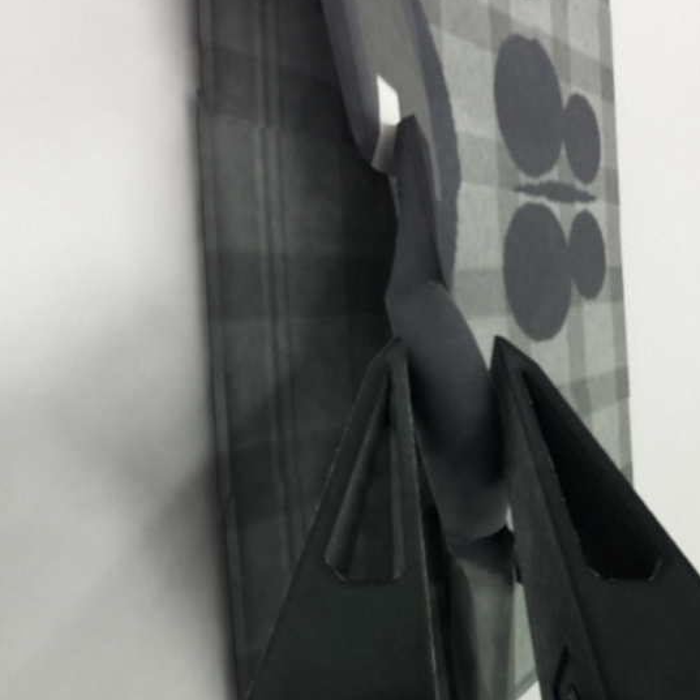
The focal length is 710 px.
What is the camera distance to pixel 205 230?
14.1 cm

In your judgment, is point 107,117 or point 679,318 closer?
point 107,117

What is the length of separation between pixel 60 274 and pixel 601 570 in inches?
3.83

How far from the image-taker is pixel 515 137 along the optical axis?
22.0cm

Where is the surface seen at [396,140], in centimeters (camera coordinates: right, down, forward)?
(1.0, -4.3, 14.4)

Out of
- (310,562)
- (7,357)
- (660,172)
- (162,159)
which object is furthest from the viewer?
(660,172)

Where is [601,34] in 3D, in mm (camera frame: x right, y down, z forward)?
(98, -122, 270)

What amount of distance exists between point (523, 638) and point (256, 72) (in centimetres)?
17.1

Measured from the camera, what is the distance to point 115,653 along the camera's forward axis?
5.16 inches

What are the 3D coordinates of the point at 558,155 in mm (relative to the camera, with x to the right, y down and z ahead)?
(72, -67, 242)

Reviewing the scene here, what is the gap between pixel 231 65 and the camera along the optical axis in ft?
0.472

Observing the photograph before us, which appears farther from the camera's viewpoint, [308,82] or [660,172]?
[660,172]

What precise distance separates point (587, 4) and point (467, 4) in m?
0.088

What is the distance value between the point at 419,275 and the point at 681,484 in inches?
11.35

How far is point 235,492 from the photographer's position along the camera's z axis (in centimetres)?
14.5

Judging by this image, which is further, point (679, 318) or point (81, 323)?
point (679, 318)

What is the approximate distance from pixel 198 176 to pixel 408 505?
0.289ft

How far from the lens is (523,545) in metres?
0.098

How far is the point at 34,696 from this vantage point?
12.1 centimetres

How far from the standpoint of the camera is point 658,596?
0.242 feet

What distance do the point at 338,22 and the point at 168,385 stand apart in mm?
75

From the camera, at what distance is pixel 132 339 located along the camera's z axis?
0.133 meters

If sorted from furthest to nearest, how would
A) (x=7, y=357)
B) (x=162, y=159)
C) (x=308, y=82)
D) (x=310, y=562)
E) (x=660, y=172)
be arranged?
(x=660, y=172) > (x=308, y=82) > (x=162, y=159) > (x=7, y=357) > (x=310, y=562)
